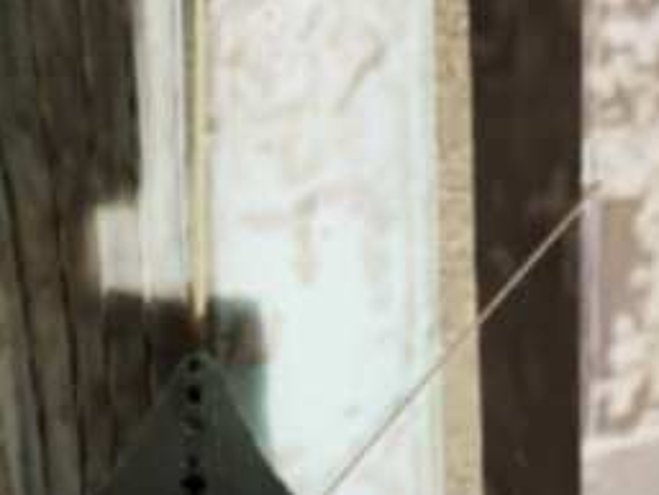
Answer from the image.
Report the depth value at the point at (x=170, y=221). [cm] Answer: 9.9 cm.
Report the depth value at the point at (x=301, y=311). [cm] Answer: 10.9 cm.
Report the depth value at the point at (x=603, y=437). [cm] Answer: 14.1 cm.
Report the depth value at the point at (x=106, y=455). [cm] Answer: 10.3 cm.
Report the depth value at the point at (x=488, y=280). [cm] Answer: 16.9 cm.
Report the depth value at the point at (x=562, y=406). [cm] Answer: 14.4 cm.
